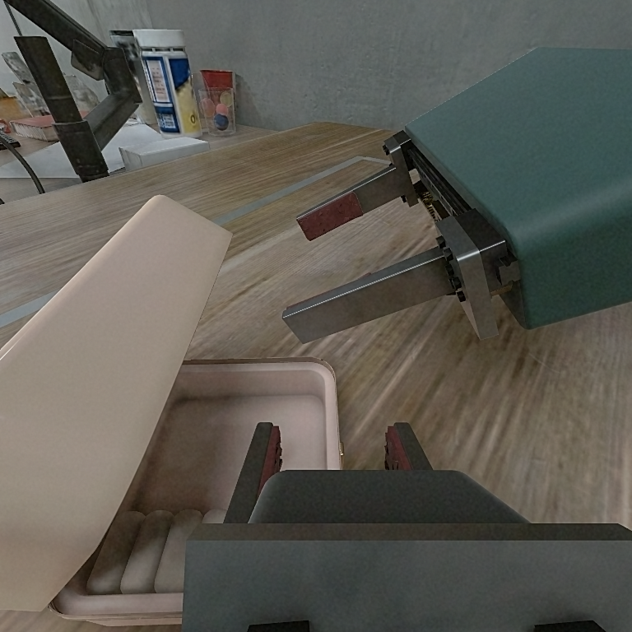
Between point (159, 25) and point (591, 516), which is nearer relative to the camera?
point (591, 516)

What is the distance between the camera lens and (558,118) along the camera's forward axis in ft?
0.362

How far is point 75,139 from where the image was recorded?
1.533ft

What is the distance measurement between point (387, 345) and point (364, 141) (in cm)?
55.8

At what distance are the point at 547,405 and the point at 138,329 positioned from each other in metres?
0.202

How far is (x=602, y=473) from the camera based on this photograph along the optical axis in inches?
5.80

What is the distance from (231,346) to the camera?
0.689ft

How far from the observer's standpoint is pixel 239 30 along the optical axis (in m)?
0.820

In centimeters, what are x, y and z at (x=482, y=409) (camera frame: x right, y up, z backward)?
(9.0, -5.1, -17.3)

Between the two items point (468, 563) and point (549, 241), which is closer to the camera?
point (468, 563)

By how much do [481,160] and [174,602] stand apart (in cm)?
17.9

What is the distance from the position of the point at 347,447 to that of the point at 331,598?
0.149 meters

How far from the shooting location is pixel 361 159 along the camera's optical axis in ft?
1.755

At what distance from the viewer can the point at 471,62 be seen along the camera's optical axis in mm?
570

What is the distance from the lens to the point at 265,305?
242mm

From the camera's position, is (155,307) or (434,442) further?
(434,442)

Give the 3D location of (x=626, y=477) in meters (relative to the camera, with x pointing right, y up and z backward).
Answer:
(0.142, -0.074, -0.146)
